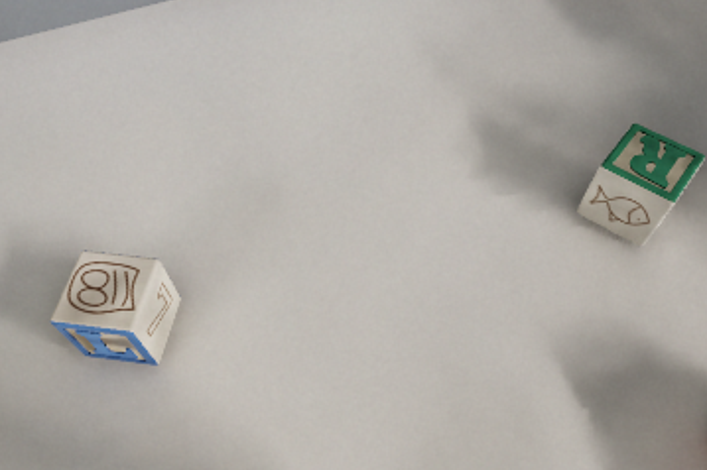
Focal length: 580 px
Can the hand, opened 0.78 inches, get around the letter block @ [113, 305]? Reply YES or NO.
NO
